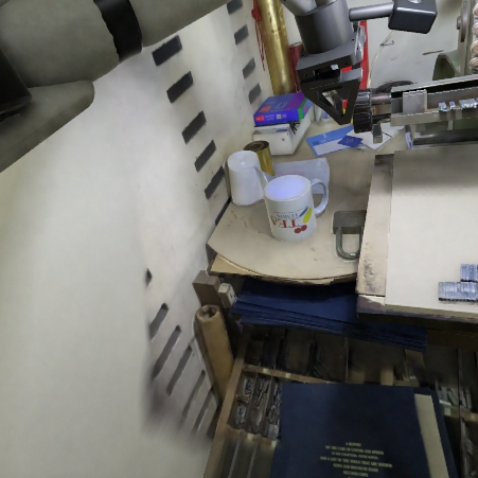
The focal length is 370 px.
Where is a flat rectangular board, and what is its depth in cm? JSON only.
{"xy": [450, 172], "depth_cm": 53.9}
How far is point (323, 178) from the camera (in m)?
0.825
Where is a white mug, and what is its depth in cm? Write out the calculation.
Position in the image: (290, 194)
Edge pixels: (296, 174), (296, 241)
Span in pixels = 241 − 174 = 67 px
Physical span ≈ 12.4 cm
Distance from the camera = focal length × physical span ÷ span in pixels = 370 × 12.4 ÷ 67 = 68.5 cm
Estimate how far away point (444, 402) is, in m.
0.630
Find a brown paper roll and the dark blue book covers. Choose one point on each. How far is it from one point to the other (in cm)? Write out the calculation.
Brown paper roll: at (220, 356), depth ≈ 73.1 cm
Dark blue book covers: at (268, 311), depth ≈ 66.4 cm
Gap in the image plane ≈ 13.5 cm
Depth gap = 73.1 − 66.4 = 6.7 cm
Distance = √(gap in the image plane² + depth gap²) = √(13.5² + 6.7²) = 15.1 cm
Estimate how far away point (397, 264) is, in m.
0.439
